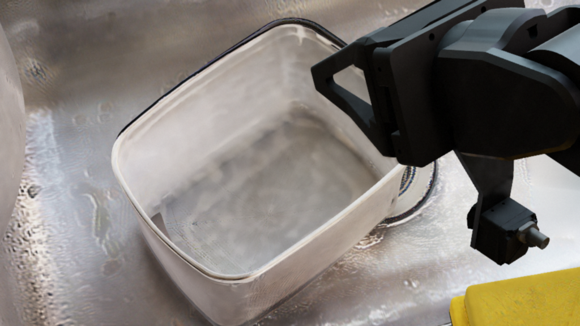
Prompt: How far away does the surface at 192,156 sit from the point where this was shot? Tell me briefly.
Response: Looks like 105 centimetres.

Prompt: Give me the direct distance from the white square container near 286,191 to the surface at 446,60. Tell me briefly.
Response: Just about 35 centimetres.

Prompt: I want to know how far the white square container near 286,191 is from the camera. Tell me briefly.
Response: 107 centimetres or so.

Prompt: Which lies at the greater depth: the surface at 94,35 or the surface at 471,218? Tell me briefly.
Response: The farther one is the surface at 94,35.

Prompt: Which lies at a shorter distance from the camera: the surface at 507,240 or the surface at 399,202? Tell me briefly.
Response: The surface at 507,240.

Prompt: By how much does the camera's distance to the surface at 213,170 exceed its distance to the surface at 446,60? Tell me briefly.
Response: Around 34 centimetres deeper.

